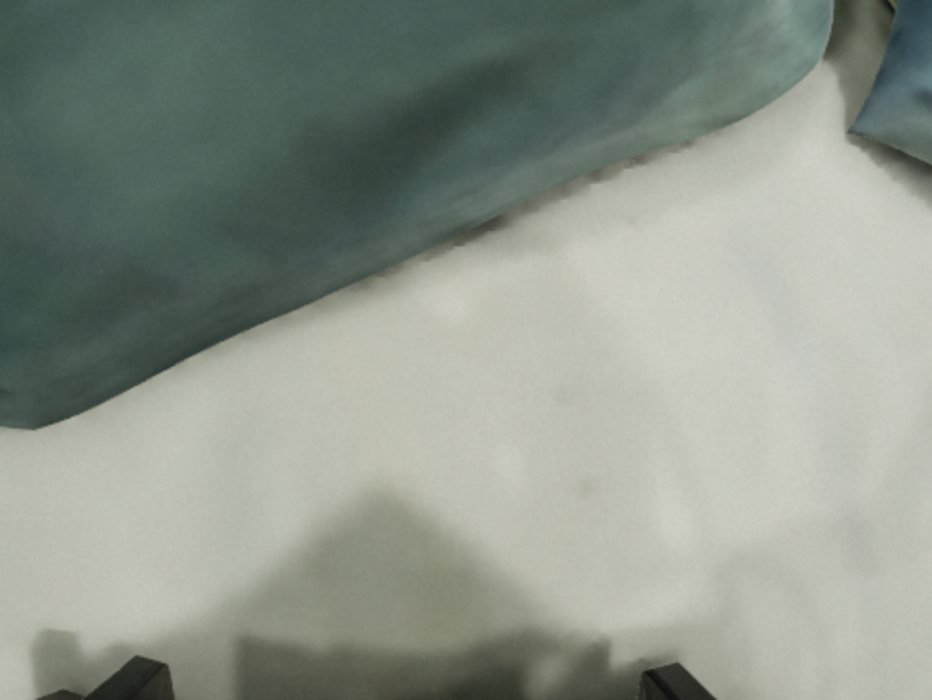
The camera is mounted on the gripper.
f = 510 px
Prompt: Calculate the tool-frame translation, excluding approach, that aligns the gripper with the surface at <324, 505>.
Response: 17 millimeters left, 38 millimeters up

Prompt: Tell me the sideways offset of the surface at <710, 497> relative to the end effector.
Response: 72 millimeters right

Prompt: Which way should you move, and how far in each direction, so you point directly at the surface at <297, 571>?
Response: 23 millimeters left, 24 millimeters up

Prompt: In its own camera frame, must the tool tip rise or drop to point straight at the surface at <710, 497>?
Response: up

